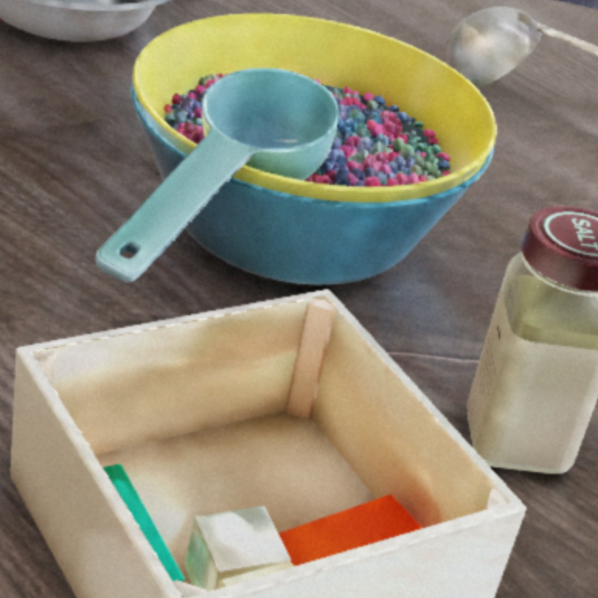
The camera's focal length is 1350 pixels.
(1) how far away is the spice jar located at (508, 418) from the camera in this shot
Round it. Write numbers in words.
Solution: Fifty-four centimetres.
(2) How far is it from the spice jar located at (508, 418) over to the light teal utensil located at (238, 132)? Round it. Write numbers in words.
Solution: Nineteen centimetres.
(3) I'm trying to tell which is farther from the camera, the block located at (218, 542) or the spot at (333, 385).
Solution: The spot at (333, 385).
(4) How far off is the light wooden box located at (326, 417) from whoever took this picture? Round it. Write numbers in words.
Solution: Fifty-five centimetres.
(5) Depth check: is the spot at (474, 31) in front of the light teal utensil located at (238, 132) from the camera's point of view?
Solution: No.
